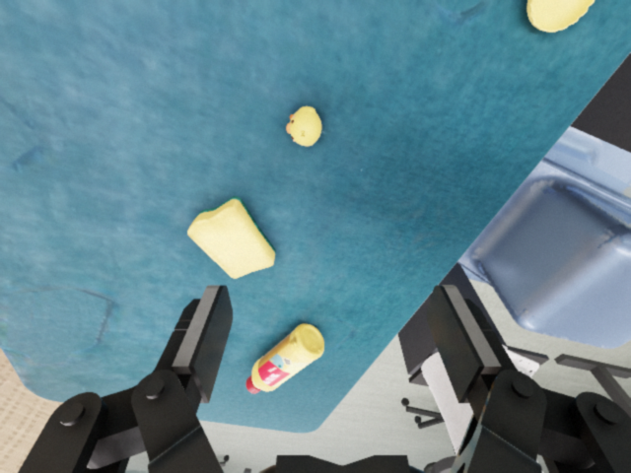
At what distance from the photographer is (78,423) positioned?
0.07m

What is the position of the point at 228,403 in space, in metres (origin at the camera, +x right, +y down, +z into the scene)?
(-0.206, 0.395, 0.689)

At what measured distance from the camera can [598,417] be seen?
2.92 inches

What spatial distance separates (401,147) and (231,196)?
0.20 m

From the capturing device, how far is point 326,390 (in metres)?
0.65

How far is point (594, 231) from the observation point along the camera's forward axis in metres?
0.40

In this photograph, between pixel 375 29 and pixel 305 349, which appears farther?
pixel 305 349

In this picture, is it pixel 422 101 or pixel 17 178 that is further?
pixel 17 178

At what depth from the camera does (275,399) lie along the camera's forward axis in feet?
2.22

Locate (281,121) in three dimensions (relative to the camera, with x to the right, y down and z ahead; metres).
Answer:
(-0.035, -0.118, 0.299)

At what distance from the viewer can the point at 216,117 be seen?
297mm

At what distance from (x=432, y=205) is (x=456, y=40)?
0.555 ft

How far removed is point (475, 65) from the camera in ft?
0.88

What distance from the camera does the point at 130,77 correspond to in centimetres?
27.5

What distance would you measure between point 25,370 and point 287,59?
79.6cm

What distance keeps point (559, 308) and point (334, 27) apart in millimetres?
484

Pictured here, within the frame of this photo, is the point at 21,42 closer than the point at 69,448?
No
